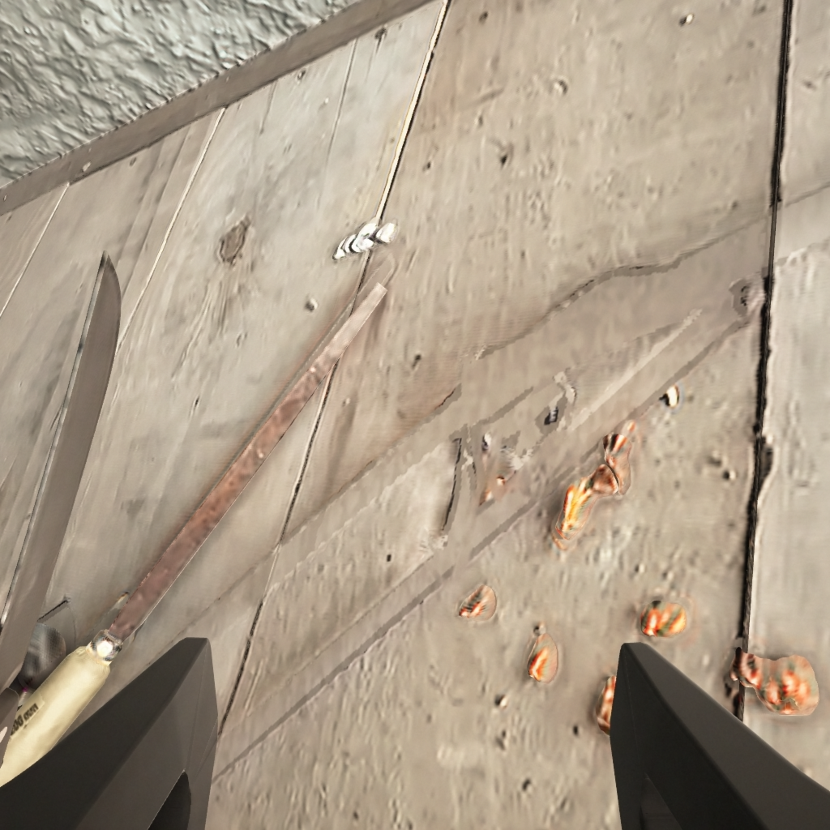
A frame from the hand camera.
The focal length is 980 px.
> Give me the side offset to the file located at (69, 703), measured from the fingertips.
Left 149 mm.
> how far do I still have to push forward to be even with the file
~233 mm.
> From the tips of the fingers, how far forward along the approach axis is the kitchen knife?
~87 mm.
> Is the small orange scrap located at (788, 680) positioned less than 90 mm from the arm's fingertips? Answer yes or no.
No.
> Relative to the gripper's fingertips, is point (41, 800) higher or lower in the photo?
Lower.
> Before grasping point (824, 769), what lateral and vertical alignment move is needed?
Right 102 mm / down 110 mm.
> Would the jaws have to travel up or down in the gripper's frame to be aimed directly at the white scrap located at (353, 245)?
Down.
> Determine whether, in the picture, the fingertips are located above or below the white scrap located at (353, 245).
Below.
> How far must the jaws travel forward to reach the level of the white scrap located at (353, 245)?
~388 mm.
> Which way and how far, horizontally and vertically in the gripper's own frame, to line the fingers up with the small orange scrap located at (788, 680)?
Right 96 mm / down 97 mm.
